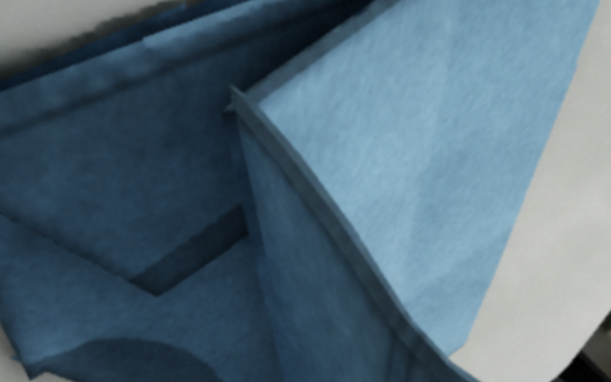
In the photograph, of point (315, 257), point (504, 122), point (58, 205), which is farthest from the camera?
point (504, 122)

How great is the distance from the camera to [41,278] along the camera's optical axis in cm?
14.0

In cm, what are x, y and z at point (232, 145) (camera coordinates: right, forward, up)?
(-1.4, 11.3, 0.8)

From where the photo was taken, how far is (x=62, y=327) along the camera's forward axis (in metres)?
0.15

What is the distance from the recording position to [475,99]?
0.18 m

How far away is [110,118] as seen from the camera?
0.391 feet

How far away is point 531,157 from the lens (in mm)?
242

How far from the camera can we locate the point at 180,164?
0.446ft

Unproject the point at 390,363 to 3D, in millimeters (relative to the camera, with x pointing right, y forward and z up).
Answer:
(12, 78, -24)

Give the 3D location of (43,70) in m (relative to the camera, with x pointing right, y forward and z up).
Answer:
(-0.047, 0.112, 0.021)

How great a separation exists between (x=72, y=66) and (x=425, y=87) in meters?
0.09

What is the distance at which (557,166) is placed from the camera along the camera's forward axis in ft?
0.95

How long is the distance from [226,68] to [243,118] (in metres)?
0.02

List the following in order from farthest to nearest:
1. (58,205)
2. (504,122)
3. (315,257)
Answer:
(504,122) → (58,205) → (315,257)

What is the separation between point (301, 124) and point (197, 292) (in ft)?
0.25

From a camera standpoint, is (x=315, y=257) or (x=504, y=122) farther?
(x=504, y=122)

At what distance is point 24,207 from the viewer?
4.74 inches

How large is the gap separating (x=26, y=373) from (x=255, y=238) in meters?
0.08

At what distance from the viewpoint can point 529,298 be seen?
43.5 cm

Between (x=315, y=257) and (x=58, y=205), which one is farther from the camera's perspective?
(x=58, y=205)

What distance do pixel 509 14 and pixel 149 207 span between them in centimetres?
11.2

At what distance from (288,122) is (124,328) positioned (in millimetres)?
88
